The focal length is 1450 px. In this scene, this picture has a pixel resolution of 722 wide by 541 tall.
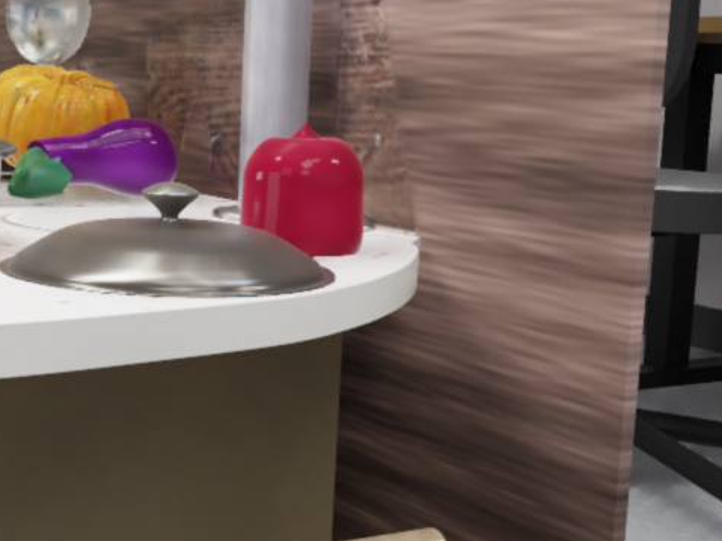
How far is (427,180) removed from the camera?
0.517 meters

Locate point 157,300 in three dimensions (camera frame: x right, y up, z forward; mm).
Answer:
(-50, -7, 353)

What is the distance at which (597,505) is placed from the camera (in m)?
0.454

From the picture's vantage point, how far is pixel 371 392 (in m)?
0.549

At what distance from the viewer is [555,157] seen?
464 millimetres

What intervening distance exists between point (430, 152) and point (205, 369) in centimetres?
11.2

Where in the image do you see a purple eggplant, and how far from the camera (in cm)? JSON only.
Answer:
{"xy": [140, 145], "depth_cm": 59.1}

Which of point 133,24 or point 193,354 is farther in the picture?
point 133,24

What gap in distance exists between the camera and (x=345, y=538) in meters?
0.567

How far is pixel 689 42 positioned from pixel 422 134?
1367 millimetres

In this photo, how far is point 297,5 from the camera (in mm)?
544

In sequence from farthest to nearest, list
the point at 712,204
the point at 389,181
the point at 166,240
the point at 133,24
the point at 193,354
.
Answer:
the point at 712,204, the point at 133,24, the point at 389,181, the point at 166,240, the point at 193,354

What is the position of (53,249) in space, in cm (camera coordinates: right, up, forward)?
(-8.2, 0.6, 38.1)

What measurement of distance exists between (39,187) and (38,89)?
0.205 feet

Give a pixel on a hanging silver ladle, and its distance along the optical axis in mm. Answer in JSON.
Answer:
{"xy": [33, 11], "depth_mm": 685}

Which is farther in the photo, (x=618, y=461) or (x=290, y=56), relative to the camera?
(x=290, y=56)

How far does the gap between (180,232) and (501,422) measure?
15.3cm

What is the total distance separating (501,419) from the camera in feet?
1.606

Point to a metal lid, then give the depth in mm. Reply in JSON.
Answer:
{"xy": [198, 253], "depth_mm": 373}

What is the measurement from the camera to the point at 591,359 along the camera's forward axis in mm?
454
